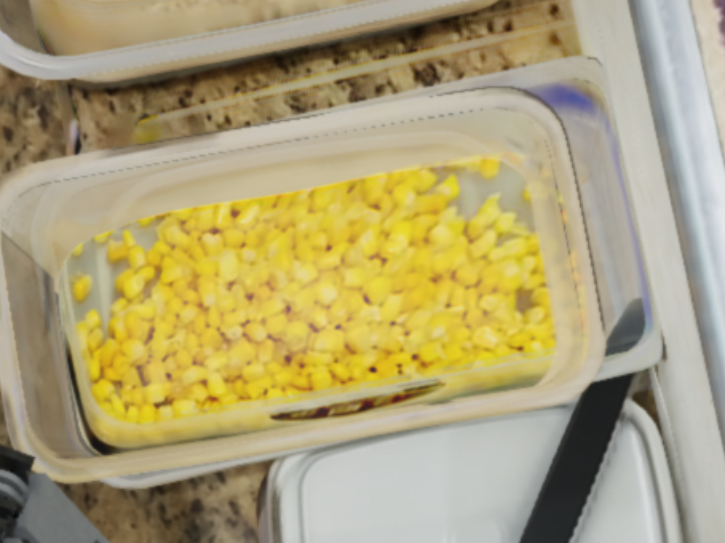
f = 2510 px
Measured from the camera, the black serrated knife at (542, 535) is 1.27 meters away.
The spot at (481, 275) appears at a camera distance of 1.23 meters.
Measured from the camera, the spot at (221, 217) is 1.24 meters away.
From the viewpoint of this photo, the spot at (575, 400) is 1.29 meters away.
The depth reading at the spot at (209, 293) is 1.23 meters.
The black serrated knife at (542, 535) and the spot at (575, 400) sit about 0.07 meters from each other.
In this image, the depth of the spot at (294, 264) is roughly 1.23 meters.
